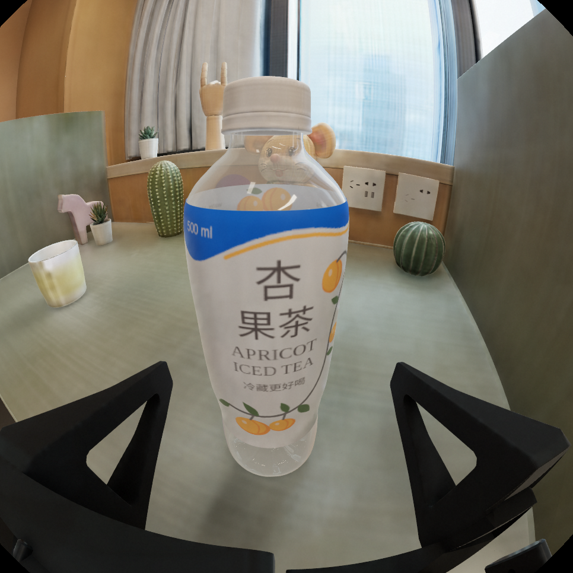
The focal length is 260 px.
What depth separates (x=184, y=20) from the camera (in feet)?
2.056

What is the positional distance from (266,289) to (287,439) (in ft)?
0.309

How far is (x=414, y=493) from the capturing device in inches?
2.82

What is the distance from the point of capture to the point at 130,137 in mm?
810

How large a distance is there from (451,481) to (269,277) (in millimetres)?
104

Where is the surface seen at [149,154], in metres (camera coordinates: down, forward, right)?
(-0.385, 0.629, -0.399)

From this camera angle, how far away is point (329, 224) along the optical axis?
74 millimetres

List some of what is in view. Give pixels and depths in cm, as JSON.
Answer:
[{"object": "small potted succulent", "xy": [146, 147], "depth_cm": 61.4}, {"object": "iced tea bottle", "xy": [253, 291], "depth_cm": 7.5}]

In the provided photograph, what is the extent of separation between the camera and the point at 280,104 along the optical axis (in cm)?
6.4

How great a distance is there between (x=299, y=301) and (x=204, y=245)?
0.108 feet

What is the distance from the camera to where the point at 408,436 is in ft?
0.281

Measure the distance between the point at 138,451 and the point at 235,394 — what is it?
0.048 meters

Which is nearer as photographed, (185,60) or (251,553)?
(251,553)

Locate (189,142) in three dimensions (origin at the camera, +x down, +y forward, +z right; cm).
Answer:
(-53.3, 82.6, -35.6)

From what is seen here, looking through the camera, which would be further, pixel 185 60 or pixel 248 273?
pixel 185 60

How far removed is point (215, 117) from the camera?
60.9 centimetres

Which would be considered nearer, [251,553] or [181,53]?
[251,553]

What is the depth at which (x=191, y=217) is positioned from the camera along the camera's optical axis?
74 mm
